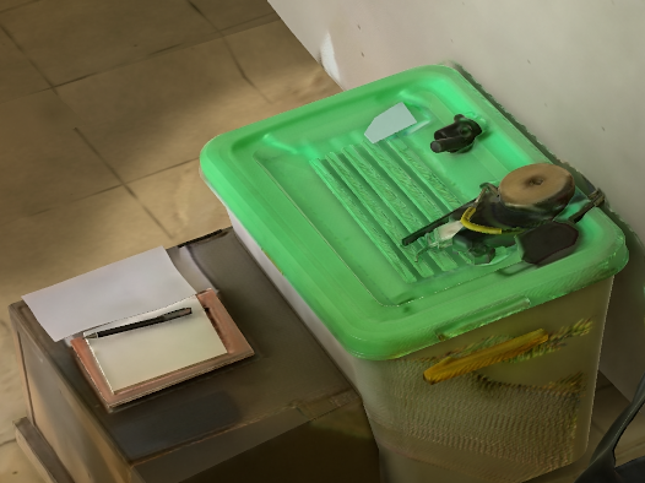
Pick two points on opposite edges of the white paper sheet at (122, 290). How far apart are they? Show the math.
Physical size ≈ 20.1 cm
Edge pixels: (38, 321), (178, 270)
Apparent size = √((178 - 38)² + (321 - 270)²) = 149 px
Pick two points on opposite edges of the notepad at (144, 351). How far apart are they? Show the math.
Physical size ≈ 20.2 cm
Edge pixels: (88, 373), (232, 319)
Apparent size = √((232 - 88)² + (373 - 319)²) = 154 px
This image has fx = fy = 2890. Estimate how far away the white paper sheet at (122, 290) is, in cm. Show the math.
Distance = focal length × physical size / apparent size = 2890 × 20.1 / 149 = 389.9 cm
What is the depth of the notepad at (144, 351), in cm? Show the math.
Distance = focal length × physical size / apparent size = 2890 × 20.2 / 154 = 379.1 cm
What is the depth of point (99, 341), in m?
3.723
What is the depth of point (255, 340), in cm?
372.4
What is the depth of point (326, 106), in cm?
392.1
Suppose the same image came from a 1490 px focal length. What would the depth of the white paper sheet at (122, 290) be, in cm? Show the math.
Distance = focal length × physical size / apparent size = 1490 × 20.1 / 149 = 201.0 cm
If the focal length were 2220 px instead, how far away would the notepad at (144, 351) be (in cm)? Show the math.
Distance = focal length × physical size / apparent size = 2220 × 20.2 / 154 = 291.2 cm
